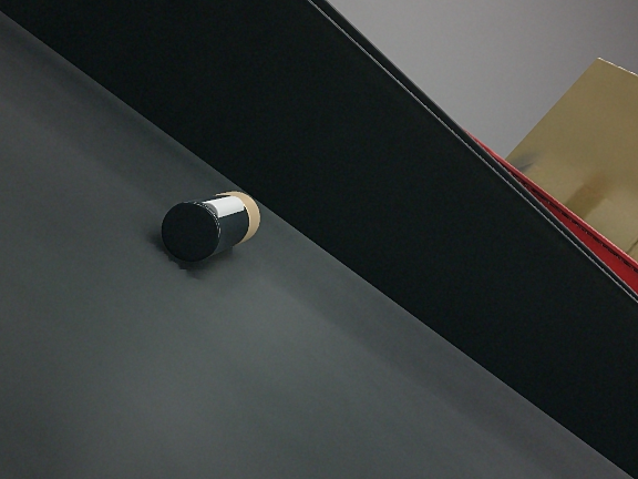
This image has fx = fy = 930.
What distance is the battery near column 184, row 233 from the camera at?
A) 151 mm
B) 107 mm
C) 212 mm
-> C) 212 mm
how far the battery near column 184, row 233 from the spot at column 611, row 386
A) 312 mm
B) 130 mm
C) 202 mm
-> A) 312 mm
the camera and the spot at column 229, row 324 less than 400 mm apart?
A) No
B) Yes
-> B) Yes
